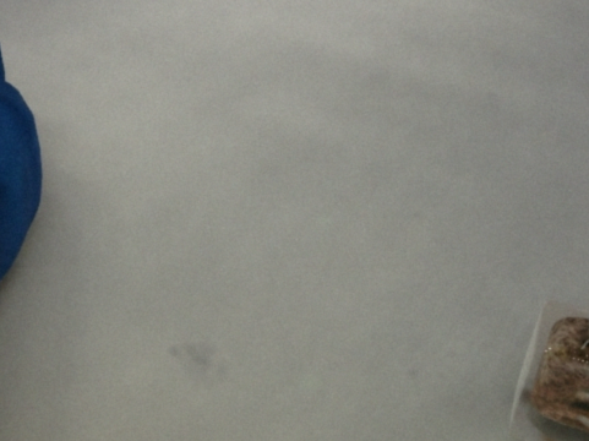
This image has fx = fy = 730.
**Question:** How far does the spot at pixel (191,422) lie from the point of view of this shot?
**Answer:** ~180 mm

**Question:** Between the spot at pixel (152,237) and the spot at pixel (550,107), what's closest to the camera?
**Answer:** The spot at pixel (152,237)

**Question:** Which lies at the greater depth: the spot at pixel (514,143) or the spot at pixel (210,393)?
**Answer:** The spot at pixel (514,143)

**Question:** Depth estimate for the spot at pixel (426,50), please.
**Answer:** ~339 mm

